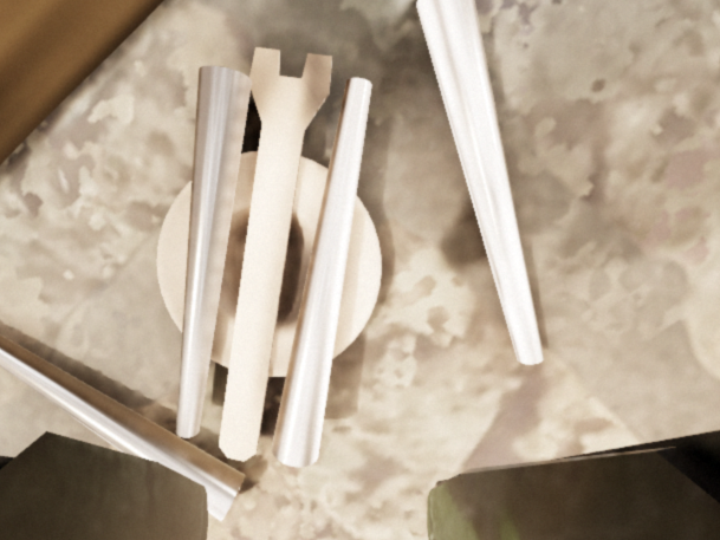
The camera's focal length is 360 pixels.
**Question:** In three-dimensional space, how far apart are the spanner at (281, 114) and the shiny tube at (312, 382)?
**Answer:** roughly 4.4 inches

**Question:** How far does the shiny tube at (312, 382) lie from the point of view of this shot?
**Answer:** roughly 5.8 inches

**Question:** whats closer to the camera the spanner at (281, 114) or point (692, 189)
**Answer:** the spanner at (281, 114)

